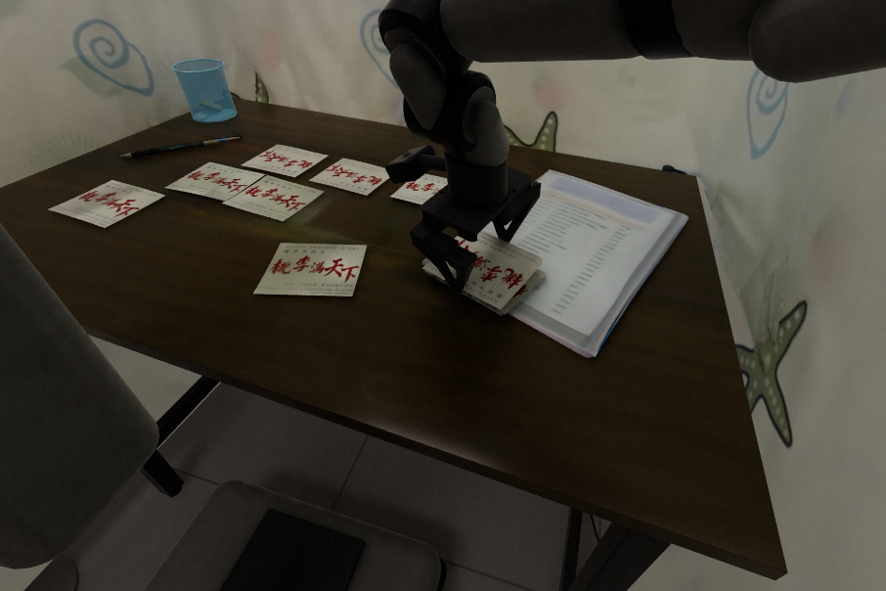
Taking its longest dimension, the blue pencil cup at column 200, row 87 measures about 5.0 in.
